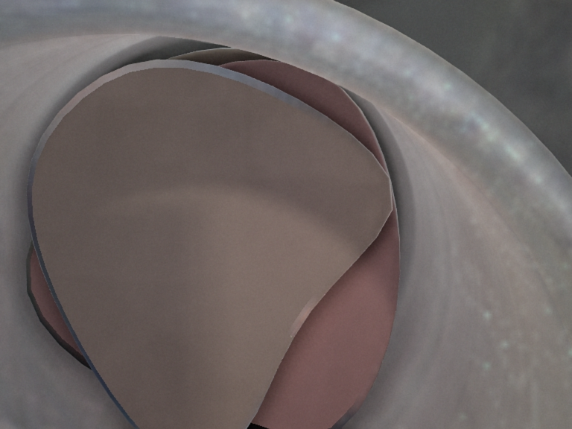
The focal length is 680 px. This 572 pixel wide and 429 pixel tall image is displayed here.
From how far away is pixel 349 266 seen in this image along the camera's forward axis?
0.103 meters

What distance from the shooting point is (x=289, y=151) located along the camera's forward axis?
0.343 ft

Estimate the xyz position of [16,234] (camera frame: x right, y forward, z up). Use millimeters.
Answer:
(-48, 121, -4)

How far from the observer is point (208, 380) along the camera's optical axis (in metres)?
0.109

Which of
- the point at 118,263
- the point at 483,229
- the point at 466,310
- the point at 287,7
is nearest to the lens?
the point at 287,7

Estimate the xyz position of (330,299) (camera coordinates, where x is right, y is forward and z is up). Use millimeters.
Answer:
(7, 108, -13)

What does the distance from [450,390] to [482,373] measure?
0.011 metres

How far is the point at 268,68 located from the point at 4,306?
0.193 ft

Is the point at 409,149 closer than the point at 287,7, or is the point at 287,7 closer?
the point at 287,7

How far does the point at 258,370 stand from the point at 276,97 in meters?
0.043

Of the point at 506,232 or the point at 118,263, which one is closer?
the point at 506,232

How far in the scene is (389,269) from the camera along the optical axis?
0.105m

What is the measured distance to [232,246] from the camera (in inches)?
4.21

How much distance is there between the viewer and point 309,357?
4.28 inches

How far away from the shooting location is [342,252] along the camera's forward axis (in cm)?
10.3

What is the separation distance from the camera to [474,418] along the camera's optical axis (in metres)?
0.081
